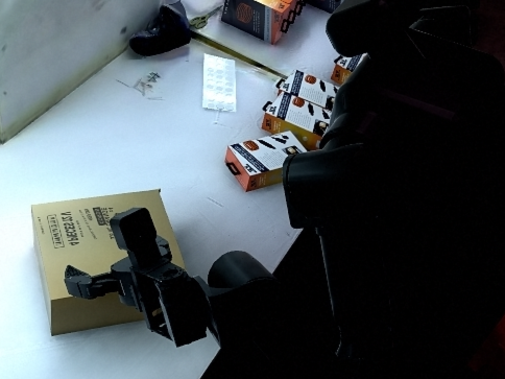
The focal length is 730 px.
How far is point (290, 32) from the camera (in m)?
2.00
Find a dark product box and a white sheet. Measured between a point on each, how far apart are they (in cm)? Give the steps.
Dark product box: pixel (268, 17), depth ≈ 190.4 cm
White sheet: pixel (223, 73), depth ≈ 186.1 cm
Gap in the image plane ≈ 19.6 cm
Depth gap = 190.4 - 186.1 = 4.3 cm
Distance = sqrt(gap in the image plane^2 + depth gap^2) = sqrt(19.6^2 + 4.3^2) = 20.1 cm
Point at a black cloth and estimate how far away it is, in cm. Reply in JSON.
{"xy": [171, 22], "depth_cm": 192.3}
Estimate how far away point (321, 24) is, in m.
2.05
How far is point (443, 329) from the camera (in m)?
1.38
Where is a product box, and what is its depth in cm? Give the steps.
Pixel: (256, 162)
Opposite edges: (260, 137), (272, 184)
Size in the image = sqrt((272 - 260)^2 + (184 - 137)^2) = 49 px
Real size ≈ 11.1 cm
Distance from the camera = focal length * real size / size in the image = 730 * 11.1 / 49 = 165.4 cm
